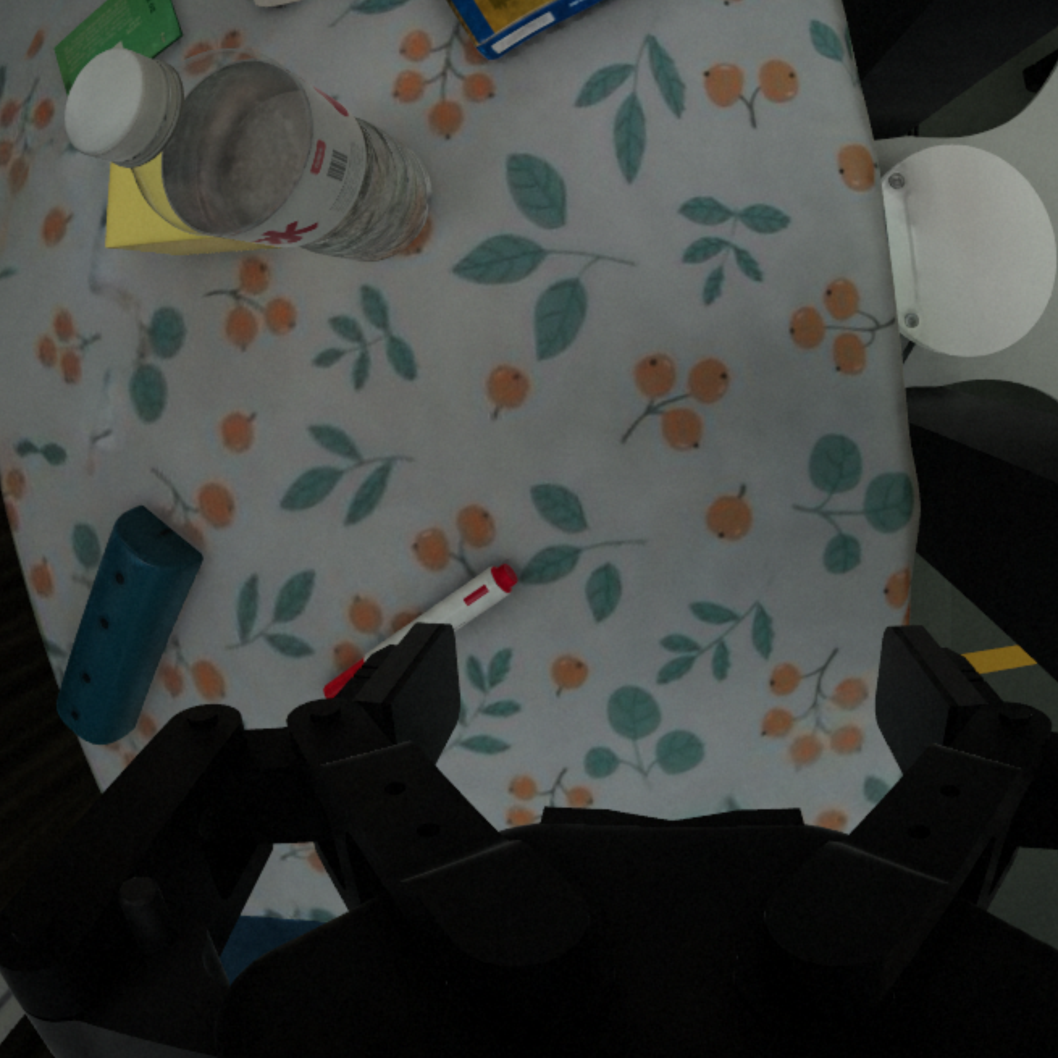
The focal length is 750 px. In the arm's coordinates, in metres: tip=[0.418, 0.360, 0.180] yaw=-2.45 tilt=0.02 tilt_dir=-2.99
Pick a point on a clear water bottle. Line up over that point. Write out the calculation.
Clear water bottle: at (288, 134)
Where the gripper would land: (657, 457)
Error right in the image ≈ -0.115 m
Error up in the image ≈ 0.132 m
Image right, in the arm's axes = (cos(yaw), sin(yaw)) = (cos(-2.45), sin(-2.45)) = (-0.770, -0.638)
Image up, in the arm's axes = (-sin(yaw), cos(yaw)) = (0.638, -0.770)
Move = error right × image right + error up × image up = -0.115 × (-0.770, -0.638) + 0.132 × (0.638, -0.770) = (0.173, -0.028) m
Goal = tip + move = (0.418, 0.360) + (0.173, -0.028) = (0.591, 0.332) m
Distance to move = √(0.173² + (-0.028)²) = 0.175 m
Already lined up (within 0.02 m)? 0.175 ≥ 0.02, so no
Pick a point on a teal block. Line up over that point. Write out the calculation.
Teal block: at (157, 575)
Where the gripper would land: (657, 457)
Error right in the image ≈ -0.283 m
Error up in the image ≈ -0.060 m
Image right, in the arm's axes = (cos(yaw), sin(yaw)) = (cos(-2.45), sin(-2.45)) = (-0.770, -0.638)
Image up, in the arm's axes = (-sin(yaw), cos(yaw)) = (0.638, -0.770)
Move = error right × image right + error up × image up = -0.283 × (-0.770, -0.638) + (-0.060) × (0.638, -0.770) = (0.180, 0.227) m
Goal = tip + move = (0.418, 0.360) + (0.180, 0.227) = (0.598, 0.587) m
Distance to move = √(0.180² + 0.227²) = 0.290 m
Already lined up (within 0.02 m)? 0.290 ≥ 0.02, so no
